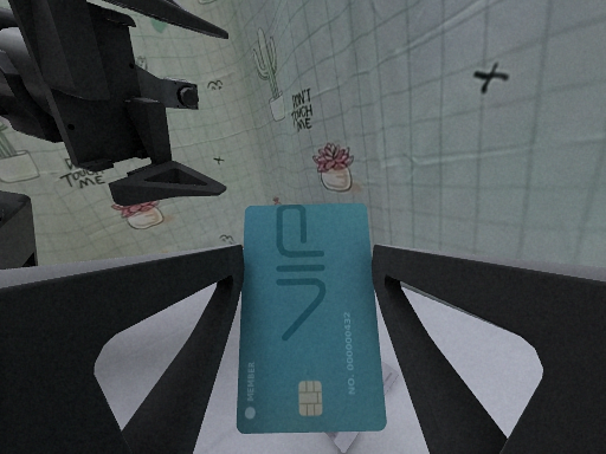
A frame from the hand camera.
(1) How much extra depth does pixel (58, 89) have over the teal card seen at (315, 352)? Say it as you would aloud.
Solution: Five centimetres.
(2) Less than 6 centimetres from the camera: is that where pixel (285, 271) is? Reply YES or NO.
Solution: NO.
(3) What's the z-distance of pixel (417, 330) from the camera? Say it as you would aloud.
Solution: Six centimetres.
(4) From the camera, how far is pixel (47, 21)? Say it as you would aloud.
Solution: Eleven centimetres.
